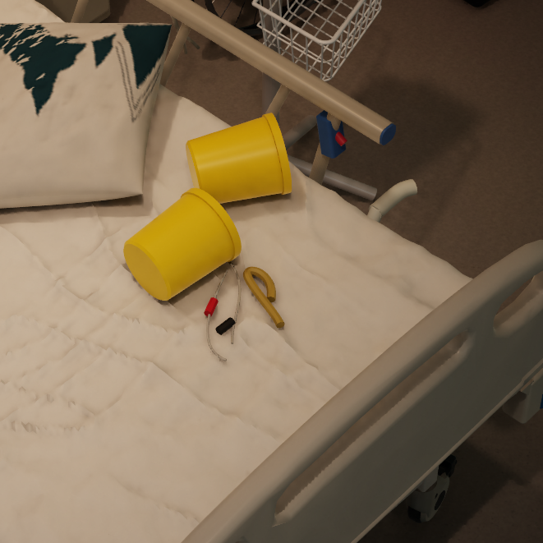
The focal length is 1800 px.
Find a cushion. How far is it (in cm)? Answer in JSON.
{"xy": [93, 98], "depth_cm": 287.7}
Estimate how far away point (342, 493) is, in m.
2.474
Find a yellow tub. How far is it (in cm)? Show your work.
Position in the image: (186, 240)
Edge pixels: (135, 278), (227, 212)
Size in the image = sqrt((227 - 135)^2 + (278 - 212)^2) = 113 px
Actual size ≈ 17.6 cm
Distance = focal length * actual size / size in the image = 1800 * 17.6 / 113 = 280.4 cm
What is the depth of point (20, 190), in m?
2.858
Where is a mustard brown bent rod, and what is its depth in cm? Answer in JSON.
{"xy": [265, 278], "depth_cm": 277.3}
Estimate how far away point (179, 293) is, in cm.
278.6
